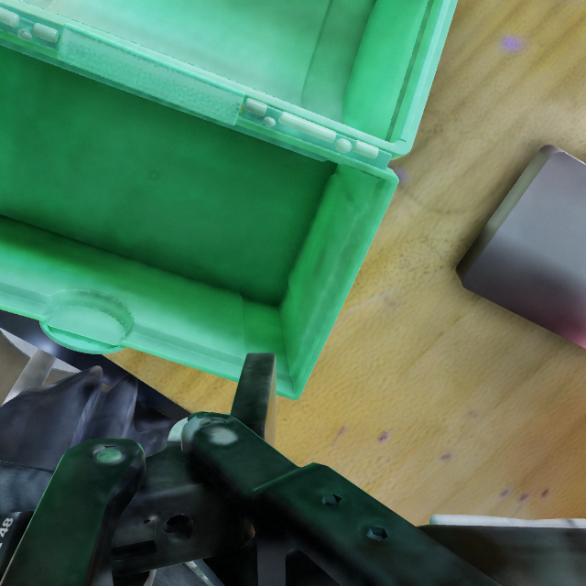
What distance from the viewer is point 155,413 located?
4.379 ft

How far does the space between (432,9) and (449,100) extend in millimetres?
49

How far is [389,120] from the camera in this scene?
18.1 centimetres

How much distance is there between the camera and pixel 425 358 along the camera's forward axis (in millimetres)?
269

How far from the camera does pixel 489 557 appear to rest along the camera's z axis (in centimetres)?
8.7

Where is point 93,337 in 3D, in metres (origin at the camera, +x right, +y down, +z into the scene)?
(-0.060, 0.013, 0.191)

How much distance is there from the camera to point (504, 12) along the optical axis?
214 millimetres

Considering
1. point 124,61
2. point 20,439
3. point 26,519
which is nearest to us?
point 124,61

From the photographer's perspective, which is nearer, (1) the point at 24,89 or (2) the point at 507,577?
(2) the point at 507,577

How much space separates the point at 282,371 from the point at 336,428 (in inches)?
3.34

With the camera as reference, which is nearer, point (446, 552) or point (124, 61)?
point (446, 552)

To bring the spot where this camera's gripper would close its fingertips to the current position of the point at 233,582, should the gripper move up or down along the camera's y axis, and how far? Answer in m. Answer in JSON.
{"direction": "down", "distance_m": 0.030}

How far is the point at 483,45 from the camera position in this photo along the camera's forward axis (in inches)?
8.58

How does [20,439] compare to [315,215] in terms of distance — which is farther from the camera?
[20,439]

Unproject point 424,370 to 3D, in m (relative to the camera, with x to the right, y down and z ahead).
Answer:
(0.056, 0.033, 0.271)

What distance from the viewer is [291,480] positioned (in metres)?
0.093

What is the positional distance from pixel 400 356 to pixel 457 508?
91 mm

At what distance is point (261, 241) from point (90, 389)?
1.914ft

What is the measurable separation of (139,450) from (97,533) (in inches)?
0.81

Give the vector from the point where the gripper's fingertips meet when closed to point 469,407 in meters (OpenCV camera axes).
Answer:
(0.040, 0.031, 0.111)

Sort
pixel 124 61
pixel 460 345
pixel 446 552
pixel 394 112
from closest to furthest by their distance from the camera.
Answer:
pixel 446 552
pixel 124 61
pixel 394 112
pixel 460 345

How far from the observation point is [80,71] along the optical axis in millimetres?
166

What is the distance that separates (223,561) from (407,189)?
0.161 m

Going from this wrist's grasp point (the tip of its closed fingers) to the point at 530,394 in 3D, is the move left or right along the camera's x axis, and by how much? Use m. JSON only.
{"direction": "right", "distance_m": 0.066}

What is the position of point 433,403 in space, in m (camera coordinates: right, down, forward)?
(0.062, 0.049, 0.279)

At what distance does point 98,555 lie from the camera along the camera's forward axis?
0.281ft

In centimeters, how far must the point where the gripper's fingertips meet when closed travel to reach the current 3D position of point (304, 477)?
8.4
